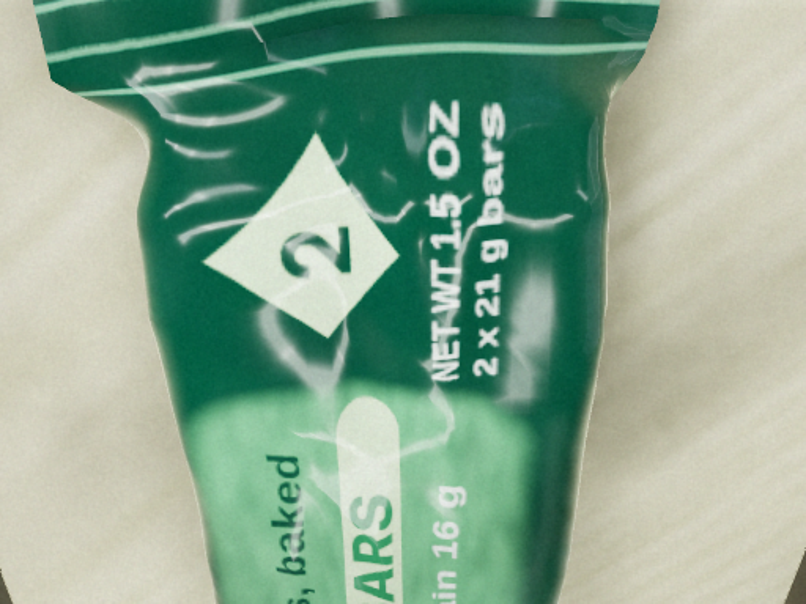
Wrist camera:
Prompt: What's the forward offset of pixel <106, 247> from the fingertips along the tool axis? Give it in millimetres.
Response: 8 mm

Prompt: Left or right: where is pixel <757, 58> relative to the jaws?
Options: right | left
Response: right

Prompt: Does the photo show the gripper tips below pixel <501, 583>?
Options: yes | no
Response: no

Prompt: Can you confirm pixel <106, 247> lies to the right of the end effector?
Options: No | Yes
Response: No

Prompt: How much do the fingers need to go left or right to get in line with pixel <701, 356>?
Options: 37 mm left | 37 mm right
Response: 37 mm right

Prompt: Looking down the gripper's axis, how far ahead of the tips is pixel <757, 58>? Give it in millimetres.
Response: 9 mm

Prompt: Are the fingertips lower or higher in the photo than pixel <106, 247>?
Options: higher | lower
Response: lower

